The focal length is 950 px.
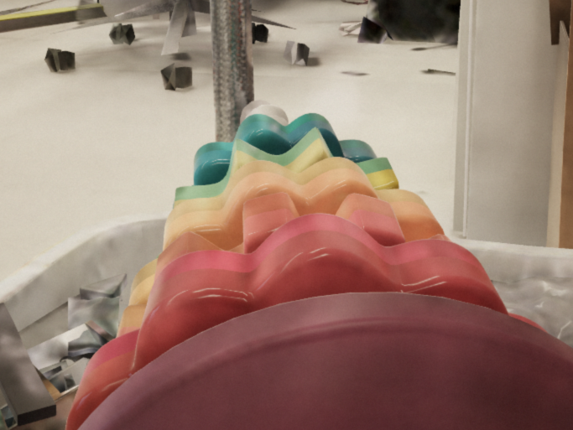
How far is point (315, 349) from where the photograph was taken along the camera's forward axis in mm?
188

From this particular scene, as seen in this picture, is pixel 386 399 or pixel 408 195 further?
pixel 408 195

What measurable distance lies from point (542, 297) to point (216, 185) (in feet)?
0.66

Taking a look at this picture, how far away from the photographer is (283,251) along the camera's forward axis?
9.31 inches

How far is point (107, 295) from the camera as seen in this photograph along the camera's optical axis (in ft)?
1.43

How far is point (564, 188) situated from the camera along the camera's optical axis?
811 mm

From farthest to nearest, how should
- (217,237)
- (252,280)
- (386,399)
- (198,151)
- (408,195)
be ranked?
(198,151)
(408,195)
(217,237)
(252,280)
(386,399)

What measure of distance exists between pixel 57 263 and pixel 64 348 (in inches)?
3.38

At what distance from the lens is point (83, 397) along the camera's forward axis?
9.47 inches

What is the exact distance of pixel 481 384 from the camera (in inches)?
7.45

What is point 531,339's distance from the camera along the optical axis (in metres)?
0.20

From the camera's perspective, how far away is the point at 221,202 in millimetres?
323

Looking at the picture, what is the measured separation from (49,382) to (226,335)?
0.679ft

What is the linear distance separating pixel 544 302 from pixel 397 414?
309 millimetres

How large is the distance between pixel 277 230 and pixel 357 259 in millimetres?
32

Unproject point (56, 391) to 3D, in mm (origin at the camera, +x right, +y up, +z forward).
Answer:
(-89, -68, 372)

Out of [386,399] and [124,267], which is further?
[124,267]

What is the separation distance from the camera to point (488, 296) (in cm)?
23.2

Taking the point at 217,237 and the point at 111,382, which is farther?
the point at 217,237

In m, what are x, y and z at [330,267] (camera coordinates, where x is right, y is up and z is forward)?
(0.011, -0.013, 0.228)

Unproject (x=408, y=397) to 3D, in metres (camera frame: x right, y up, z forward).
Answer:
(0.024, -0.036, 0.186)

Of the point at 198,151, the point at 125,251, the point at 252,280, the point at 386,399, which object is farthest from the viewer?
the point at 125,251

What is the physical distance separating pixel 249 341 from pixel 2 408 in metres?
0.23
